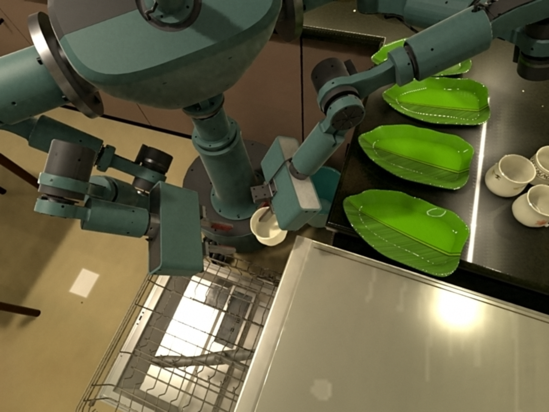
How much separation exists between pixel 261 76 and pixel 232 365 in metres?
0.991

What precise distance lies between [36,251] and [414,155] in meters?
1.825

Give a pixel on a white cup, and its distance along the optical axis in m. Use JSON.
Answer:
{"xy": [509, 177], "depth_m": 0.703}

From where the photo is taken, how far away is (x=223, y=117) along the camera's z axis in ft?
3.160

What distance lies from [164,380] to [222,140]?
912 mm

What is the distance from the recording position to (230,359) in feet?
2.945

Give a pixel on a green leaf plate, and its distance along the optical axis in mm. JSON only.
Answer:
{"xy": [427, 101], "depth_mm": 813}

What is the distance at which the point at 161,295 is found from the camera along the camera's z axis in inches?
52.68

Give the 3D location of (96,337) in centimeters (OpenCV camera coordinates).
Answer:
(-79.0, 58.4, 146.8)

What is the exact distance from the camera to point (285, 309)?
63.8 centimetres

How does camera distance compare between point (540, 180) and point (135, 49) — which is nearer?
point (135, 49)

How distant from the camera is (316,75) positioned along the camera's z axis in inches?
19.08

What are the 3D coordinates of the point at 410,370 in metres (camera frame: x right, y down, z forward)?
(0.239, 0.287, 0.578)

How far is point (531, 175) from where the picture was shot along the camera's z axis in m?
0.648

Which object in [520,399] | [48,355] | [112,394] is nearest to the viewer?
[520,399]

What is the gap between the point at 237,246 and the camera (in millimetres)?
1449

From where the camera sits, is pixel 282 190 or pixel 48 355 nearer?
pixel 282 190

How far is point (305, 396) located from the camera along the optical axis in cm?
57.3

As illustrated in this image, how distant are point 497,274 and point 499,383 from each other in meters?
0.188
